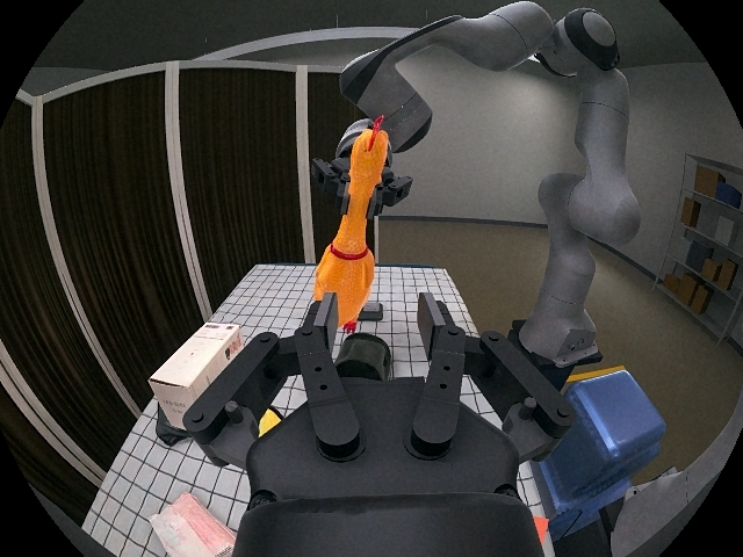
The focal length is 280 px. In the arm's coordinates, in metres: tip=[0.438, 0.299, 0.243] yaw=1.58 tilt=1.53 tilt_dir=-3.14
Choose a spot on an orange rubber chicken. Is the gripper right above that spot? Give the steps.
Orange rubber chicken: pixel (337, 268)
Where the gripper would land: (374, 493)
Gap right in the image ≈ -0.042 m
Gap up in the image ≈ 0.141 m
Image right, in the arm's axes = (cos(yaw), sin(yaw)) = (cos(1.58), sin(1.58)) = (-0.009, 1.000)
Image up, in the arm's axes = (-sin(yaw), cos(yaw)) = (-1.000, -0.009)
Move = gap right · image right + gap up · image up = -0.042 · (-0.009, 1.000) + 0.141 · (-1.000, -0.009) = (-0.141, -0.043) m
New position = tip + move = (0.438, 0.299) + (-0.141, -0.043) = (0.297, 0.256) m
Distance to move = √((-0.141)² + (-0.043)²) = 0.147 m
Lined up (within 0.02 m)? 0.147 ≥ 0.02, so no
